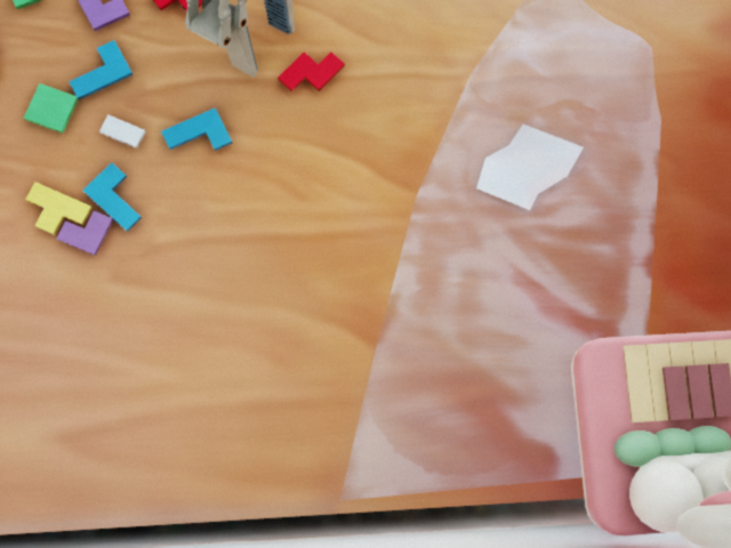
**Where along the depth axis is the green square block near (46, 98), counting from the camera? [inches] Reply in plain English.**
23.6 inches.

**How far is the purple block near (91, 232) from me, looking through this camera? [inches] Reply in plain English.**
Looks like 23.0 inches.

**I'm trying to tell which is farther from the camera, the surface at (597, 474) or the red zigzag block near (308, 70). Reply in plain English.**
My answer is the red zigzag block near (308, 70).

